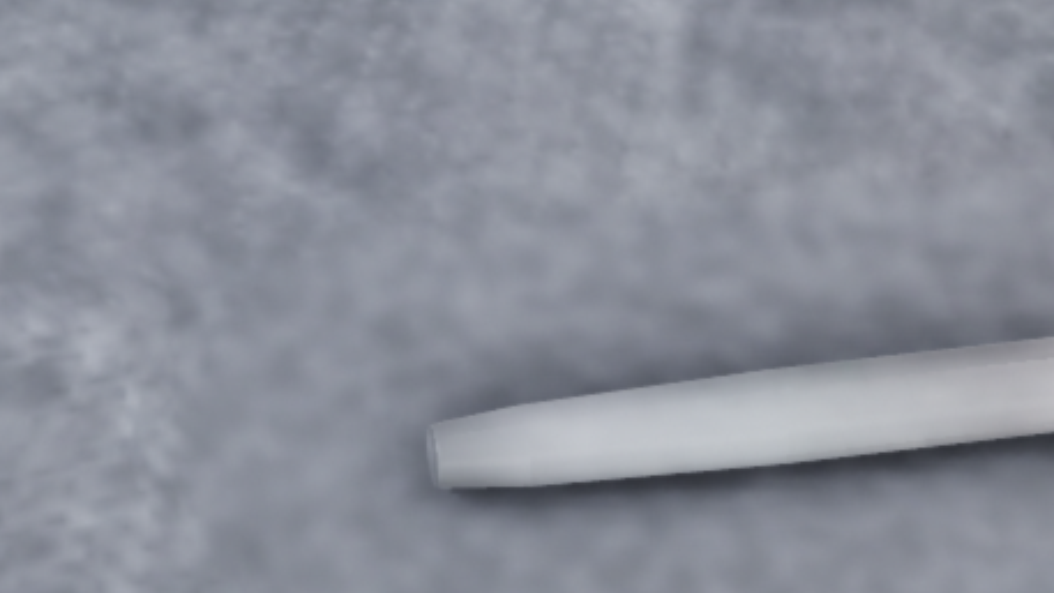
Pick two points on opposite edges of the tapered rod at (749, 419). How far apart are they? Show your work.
True size ≈ 1.2 cm
Endpoints: (744, 374), (755, 465)
Size in pixels = √((755 − 744)² + (465 − 374)²) = 92 px
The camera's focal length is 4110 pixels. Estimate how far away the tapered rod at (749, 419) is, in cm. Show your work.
Depth = focal length × true size ÷ size in pixels = 4110 × 1.2 ÷ 92 = 53.6 cm
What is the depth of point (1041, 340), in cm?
52.9
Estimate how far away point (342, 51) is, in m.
0.554
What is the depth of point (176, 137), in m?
0.544
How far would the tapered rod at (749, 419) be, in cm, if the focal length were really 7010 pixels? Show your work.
Depth = focal length × true size ÷ size in pixels = 7010 × 1.2 ÷ 92 = 91.4 cm
